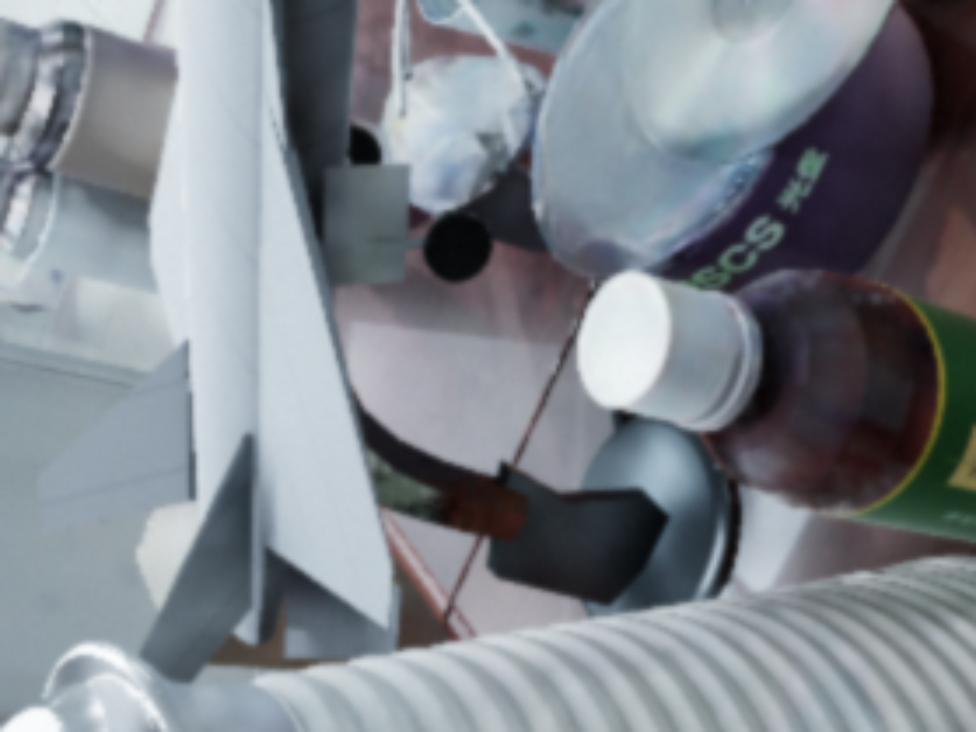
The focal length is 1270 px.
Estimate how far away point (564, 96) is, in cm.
47.8
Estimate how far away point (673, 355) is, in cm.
25.2
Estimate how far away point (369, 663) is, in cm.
25.3
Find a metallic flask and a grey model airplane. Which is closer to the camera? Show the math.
Metallic flask: pixel (85, 120), depth ≈ 60.3 cm
Grey model airplane: pixel (299, 222), depth ≈ 31.8 cm
Comparison: 31.8 < 60.3
Closer: grey model airplane
